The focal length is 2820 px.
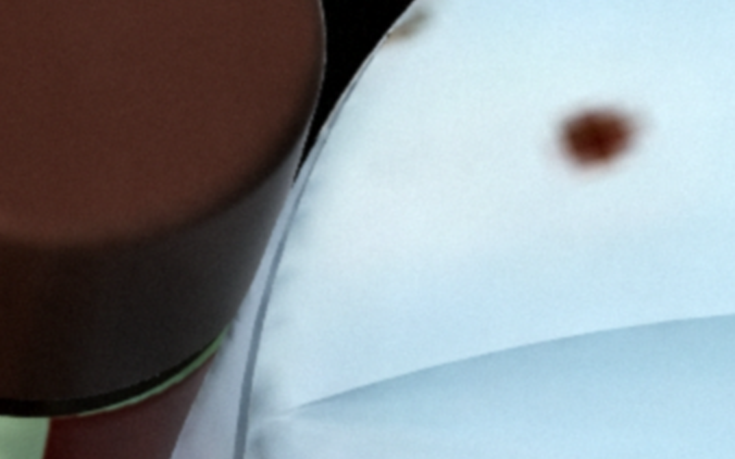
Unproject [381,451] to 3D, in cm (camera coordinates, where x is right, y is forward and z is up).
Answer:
(0.1, 24.3, -1.9)

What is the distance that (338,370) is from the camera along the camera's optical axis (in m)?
0.243

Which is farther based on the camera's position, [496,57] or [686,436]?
[496,57]

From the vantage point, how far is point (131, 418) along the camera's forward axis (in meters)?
0.299

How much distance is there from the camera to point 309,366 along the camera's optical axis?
9.65 inches

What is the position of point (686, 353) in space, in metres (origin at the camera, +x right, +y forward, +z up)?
(0.026, 0.232, -0.010)

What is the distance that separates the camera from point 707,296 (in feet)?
0.755

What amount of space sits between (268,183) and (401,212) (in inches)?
1.03

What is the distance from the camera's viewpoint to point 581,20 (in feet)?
0.847

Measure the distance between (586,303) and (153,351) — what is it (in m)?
0.065

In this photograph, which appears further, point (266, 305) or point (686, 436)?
point (266, 305)

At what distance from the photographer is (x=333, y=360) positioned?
24.4 centimetres

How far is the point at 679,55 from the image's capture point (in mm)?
249

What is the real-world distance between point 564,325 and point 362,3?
17.8cm

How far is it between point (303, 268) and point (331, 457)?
1.9 centimetres

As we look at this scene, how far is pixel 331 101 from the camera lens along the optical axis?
1.301ft

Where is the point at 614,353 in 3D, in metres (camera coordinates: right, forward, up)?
(0.020, 0.234, -0.010)

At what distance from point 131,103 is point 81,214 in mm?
14

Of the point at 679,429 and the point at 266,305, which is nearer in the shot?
the point at 679,429

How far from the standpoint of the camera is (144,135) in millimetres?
269

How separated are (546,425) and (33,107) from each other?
6.2cm
